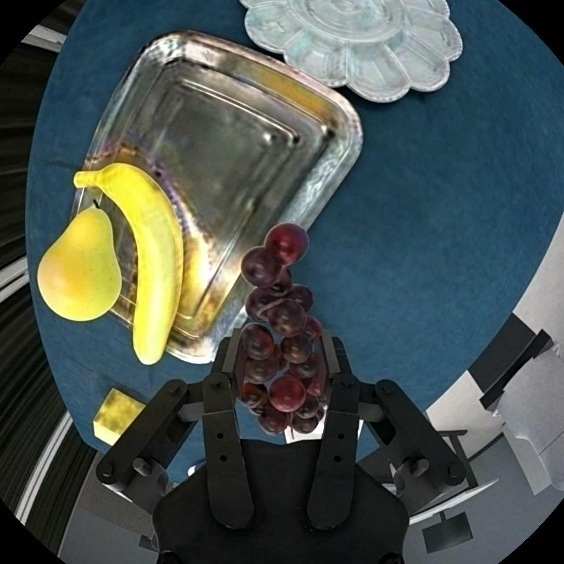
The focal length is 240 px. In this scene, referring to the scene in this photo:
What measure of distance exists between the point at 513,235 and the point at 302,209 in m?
0.233

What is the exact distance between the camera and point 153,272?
0.160m

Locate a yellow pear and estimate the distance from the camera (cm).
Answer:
(78, 281), 12.8 cm

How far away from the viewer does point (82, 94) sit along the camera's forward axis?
0.120 metres

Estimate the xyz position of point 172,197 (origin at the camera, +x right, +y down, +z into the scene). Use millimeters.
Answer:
(-83, -65, 167)

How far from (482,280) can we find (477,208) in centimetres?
8.1

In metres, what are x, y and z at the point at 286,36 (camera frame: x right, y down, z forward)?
(0.003, -0.172, 0.110)

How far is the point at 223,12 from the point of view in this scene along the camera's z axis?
0.101 meters

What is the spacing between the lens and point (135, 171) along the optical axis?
5.47 inches

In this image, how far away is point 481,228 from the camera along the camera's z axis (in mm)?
174

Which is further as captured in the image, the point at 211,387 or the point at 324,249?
the point at 324,249

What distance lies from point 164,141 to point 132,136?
0.031 m

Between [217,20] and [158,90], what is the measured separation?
0.073m

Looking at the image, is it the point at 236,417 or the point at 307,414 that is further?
the point at 307,414

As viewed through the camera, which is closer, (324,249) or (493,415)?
(324,249)

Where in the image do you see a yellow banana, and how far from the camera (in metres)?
[161, 252], 0.156 metres

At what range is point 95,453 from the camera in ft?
2.454

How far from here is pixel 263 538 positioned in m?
0.042

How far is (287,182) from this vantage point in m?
0.164
